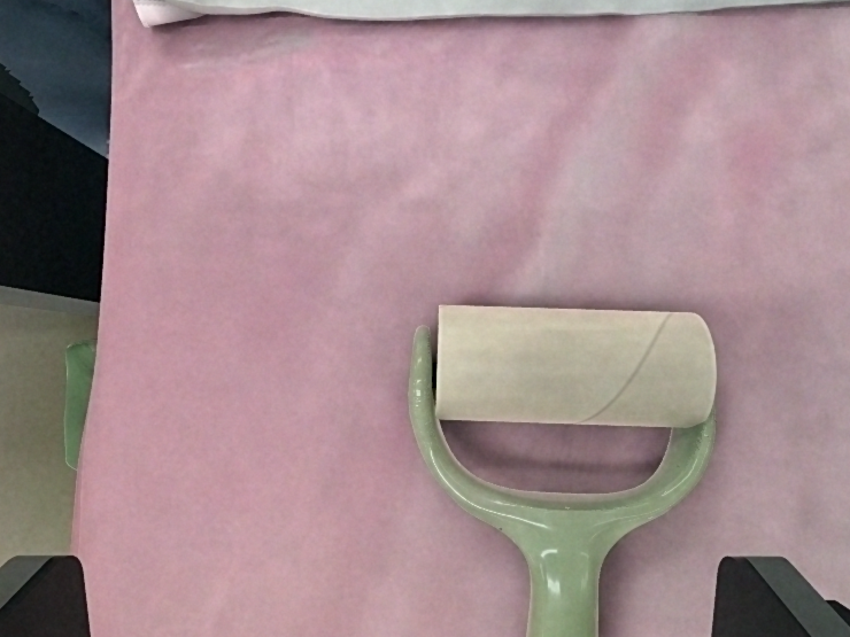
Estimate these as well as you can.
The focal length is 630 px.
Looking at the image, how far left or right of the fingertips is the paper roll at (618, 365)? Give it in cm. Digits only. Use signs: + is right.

7.1

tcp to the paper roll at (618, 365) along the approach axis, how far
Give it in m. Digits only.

0.131

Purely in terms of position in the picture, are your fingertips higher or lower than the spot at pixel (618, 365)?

lower

